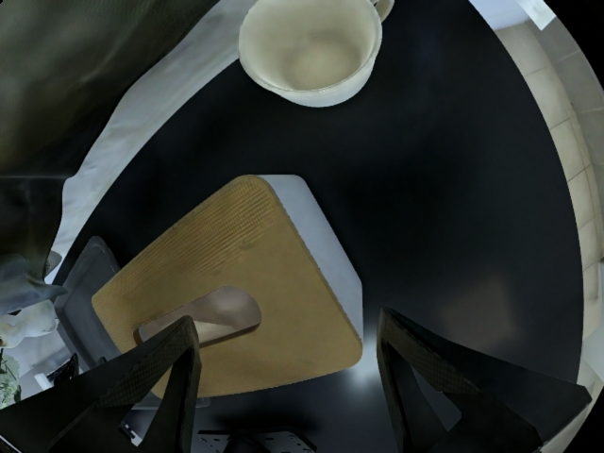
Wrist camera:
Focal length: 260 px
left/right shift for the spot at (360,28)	Right: 0.06 meters
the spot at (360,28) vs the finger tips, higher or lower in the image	Higher
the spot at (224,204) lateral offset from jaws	Left: 0.03 meters
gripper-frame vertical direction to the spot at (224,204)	Up
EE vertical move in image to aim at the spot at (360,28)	Up
